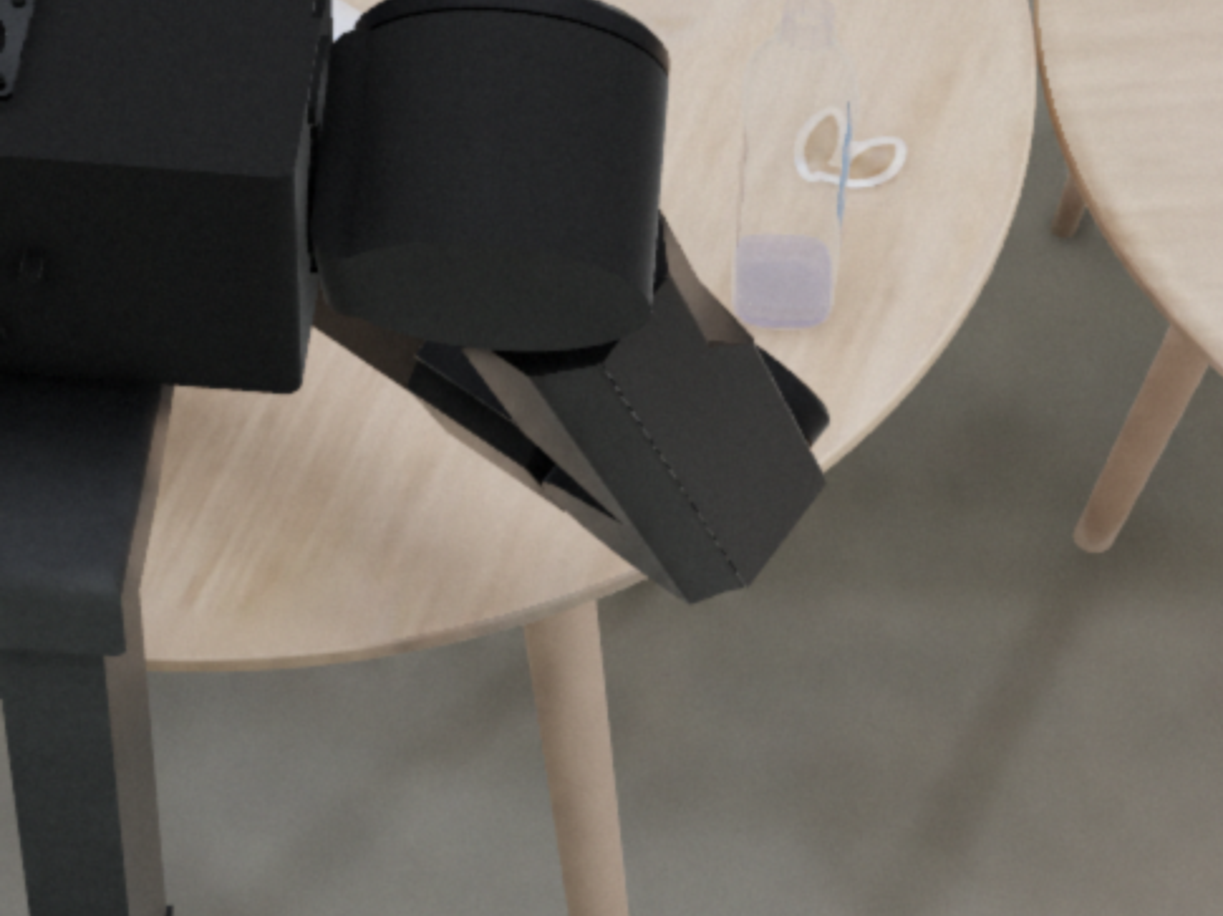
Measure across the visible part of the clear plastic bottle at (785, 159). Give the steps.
True size ≈ 5.6 cm
Edges: (741, 157), (849, 163)
Apparent size = sqrt((849 - 741)^2 + (163 - 157)^2) = 108 px
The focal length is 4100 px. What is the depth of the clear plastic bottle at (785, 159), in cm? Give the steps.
Distance from the camera = focal length * true size / apparent size = 4100 * 5.6 / 108 = 212.6 cm
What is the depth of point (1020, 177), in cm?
229.4
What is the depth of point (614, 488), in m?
1.728
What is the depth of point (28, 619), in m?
1.483
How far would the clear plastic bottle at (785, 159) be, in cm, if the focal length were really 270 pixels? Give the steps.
Distance from the camera = focal length * true size / apparent size = 270 * 5.6 / 108 = 14.0 cm
